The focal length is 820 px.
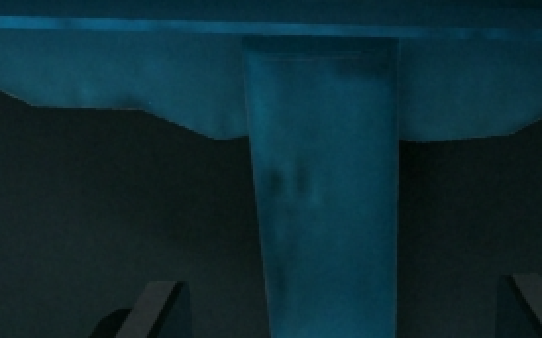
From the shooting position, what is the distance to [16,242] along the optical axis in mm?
197

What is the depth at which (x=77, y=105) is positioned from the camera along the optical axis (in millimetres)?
153

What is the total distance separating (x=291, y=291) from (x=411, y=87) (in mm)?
48

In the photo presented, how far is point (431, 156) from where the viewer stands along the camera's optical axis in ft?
0.592

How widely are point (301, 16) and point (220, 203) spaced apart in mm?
66

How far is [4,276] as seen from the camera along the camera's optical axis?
0.201m

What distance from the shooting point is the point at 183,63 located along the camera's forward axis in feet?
0.484

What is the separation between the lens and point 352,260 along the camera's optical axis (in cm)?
16.0

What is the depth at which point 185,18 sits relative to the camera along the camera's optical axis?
0.132 metres

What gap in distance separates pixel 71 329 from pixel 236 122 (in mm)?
86

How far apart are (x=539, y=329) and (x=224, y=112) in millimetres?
67

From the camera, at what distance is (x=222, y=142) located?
18.2 cm

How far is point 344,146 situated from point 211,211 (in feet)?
0.176

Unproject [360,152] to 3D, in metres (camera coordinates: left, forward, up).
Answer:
(-0.016, 0.146, 0.003)

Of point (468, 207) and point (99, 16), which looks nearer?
point (99, 16)

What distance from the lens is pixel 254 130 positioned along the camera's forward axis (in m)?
0.148

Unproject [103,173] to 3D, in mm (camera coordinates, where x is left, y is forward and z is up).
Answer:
(37, 187, -1)

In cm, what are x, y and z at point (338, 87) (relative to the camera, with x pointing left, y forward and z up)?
(-1.2, 14.0, 1.4)

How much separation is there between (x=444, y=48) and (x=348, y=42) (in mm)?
18
